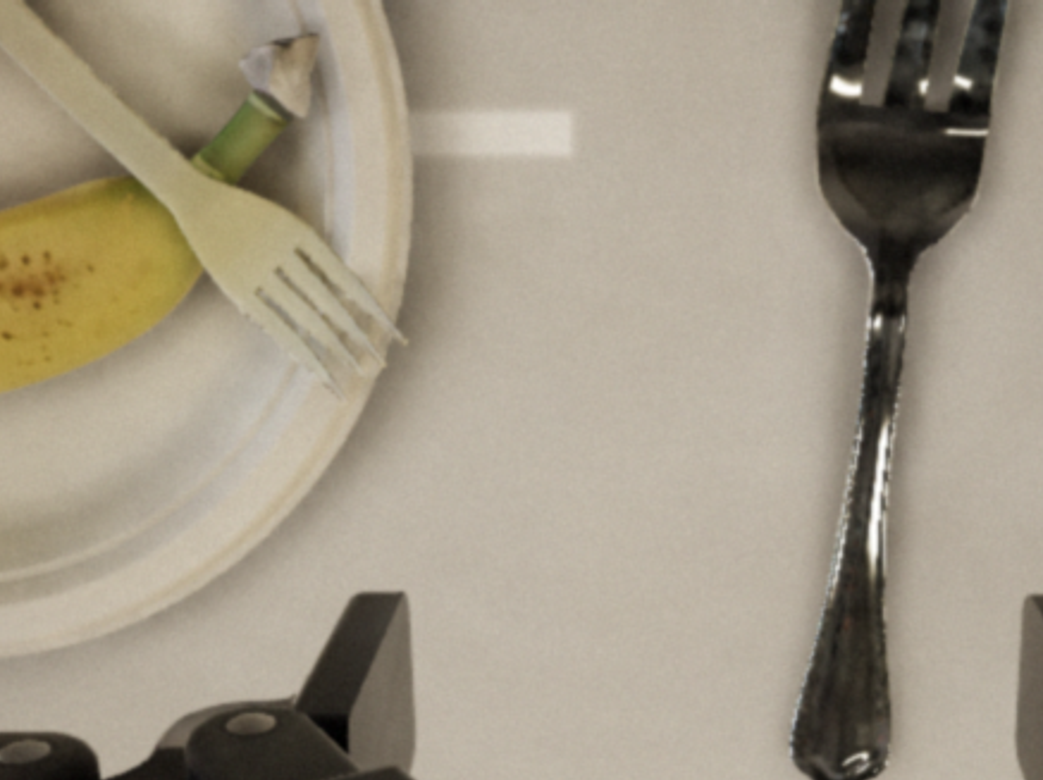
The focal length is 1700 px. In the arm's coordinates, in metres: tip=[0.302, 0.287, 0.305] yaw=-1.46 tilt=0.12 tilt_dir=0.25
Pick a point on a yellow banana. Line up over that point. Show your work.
Yellow banana: pixel (5, 268)
Spot straight below the gripper: (715, 431)
Gap right in the image: about -0.159 m
Gap up in the image: about 0.040 m
Image right, in the arm's axes = (cos(yaw), sin(yaw)) = (cos(-1.46), sin(-1.46)) = (0.111, -0.994)
Image up, in the arm's axes = (-sin(yaw), cos(yaw)) = (0.994, 0.111)
Move = gap right * image right + gap up * image up = -0.159 * (0.111, -0.994) + 0.040 * (0.994, 0.111) = (0.022, 0.162) m
New position = tip + move = (0.302, 0.287) + (0.022, 0.162) = (0.324, 0.449) m
Distance to move = sqrt(0.022^2 + 0.162^2) = 0.163 m
Lined up before the move (within 0.02 m)? 0.163 >= 0.02, so no
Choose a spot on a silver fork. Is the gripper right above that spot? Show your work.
Silver fork: pixel (929, 177)
Spot straight below the gripper: (715, 431)
Gap right in the image: about 0.050 m
Gap up in the image: about 0.061 m
Image right, in the arm's axes = (cos(yaw), sin(yaw)) = (cos(-1.46), sin(-1.46)) = (0.111, -0.994)
Image up, in the arm's axes = (-sin(yaw), cos(yaw)) = (0.994, 0.111)
Move = gap right * image right + gap up * image up = 0.050 * (0.111, -0.994) + 0.061 * (0.994, 0.111) = (0.066, -0.043) m
New position = tip + move = (0.302, 0.287) + (0.066, -0.043) = (0.368, 0.244) m
Distance to move = sqrt(0.066^2 + (-0.043)^2) = 0.079 m
Lined up (within 0.02 m)? 0.079 >= 0.02, so no
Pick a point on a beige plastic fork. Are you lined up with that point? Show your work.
Beige plastic fork: pixel (249, 249)
Spot straight below the gripper: (715, 431)
Gap right in the image: about -0.107 m
Gap up in the image: about 0.044 m
Image right, in the arm's axes = (cos(yaw), sin(yaw)) = (cos(-1.46), sin(-1.46)) = (0.111, -0.994)
Image up, in the arm's axes = (-sin(yaw), cos(yaw)) = (0.994, 0.111)
Move = gap right * image right + gap up * image up = -0.107 * (0.111, -0.994) + 0.044 * (0.994, 0.111) = (0.032, 0.111) m
New position = tip + move = (0.302, 0.287) + (0.032, 0.111) = (0.334, 0.398) m
Distance to move = sqrt(0.032^2 + 0.111^2) = 0.116 m
Lined up (within 0.02 m)? 0.116 >= 0.02, so no
